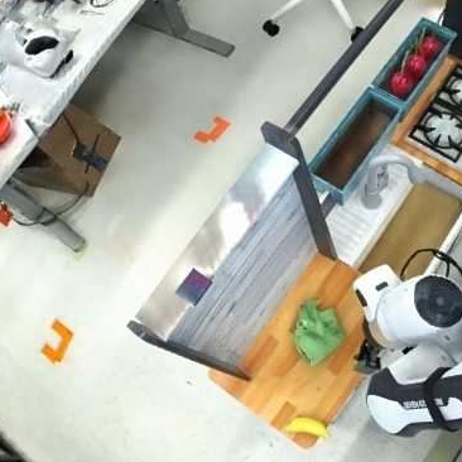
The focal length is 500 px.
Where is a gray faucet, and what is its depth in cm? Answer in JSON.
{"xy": [413, 174], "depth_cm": 101.3}
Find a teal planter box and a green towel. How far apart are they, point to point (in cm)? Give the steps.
Teal planter box: pixel (371, 107), depth ≈ 114.2 cm
Green towel: pixel (314, 338), depth ≈ 106.4 cm
Offset across the image ≈ 54.6 cm
Depth offset = 114.2 − 106.4 = 7.8 cm
Distance = √(offset across the image² + depth offset²) = √(54.6² + 7.8²) = 55.2 cm
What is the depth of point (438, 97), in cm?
121.6
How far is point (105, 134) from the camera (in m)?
2.051
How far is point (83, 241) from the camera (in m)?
1.946
